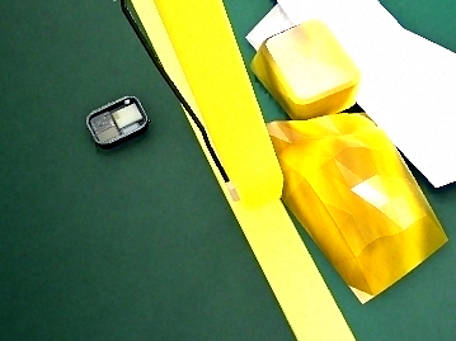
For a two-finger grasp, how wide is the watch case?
4.4 centimeters
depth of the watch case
87.7 centimeters
